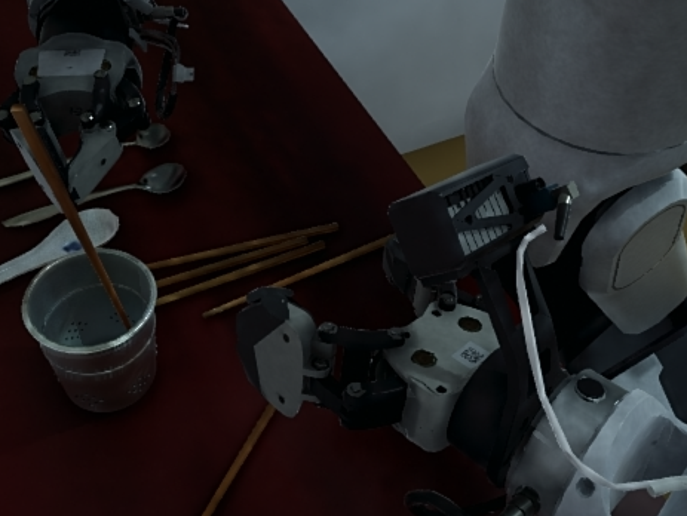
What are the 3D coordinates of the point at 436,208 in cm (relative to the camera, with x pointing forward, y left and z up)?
(27.9, -3.6, 1.9)

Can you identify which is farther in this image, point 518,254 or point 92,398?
point 92,398

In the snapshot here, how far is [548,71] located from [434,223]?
1.253 feet

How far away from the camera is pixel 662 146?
62.8 cm

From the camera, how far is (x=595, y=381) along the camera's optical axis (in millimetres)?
319

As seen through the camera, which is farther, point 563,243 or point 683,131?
point 563,243

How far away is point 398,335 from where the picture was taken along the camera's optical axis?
35.9cm

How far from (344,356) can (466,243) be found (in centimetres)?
10.3

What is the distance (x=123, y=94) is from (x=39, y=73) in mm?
56

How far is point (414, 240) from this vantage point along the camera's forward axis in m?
0.291

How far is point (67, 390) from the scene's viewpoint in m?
0.577

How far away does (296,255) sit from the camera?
0.701 metres

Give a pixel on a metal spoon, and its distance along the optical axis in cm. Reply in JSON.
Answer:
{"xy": [152, 180], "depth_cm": 74.1}

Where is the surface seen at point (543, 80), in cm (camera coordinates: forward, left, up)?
(61.4, -17.4, 15.4)

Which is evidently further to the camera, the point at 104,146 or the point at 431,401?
the point at 104,146

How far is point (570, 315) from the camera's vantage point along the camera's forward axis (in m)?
1.133

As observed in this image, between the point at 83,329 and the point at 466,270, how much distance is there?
1.353 feet

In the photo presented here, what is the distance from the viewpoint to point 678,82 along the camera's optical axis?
1.842ft
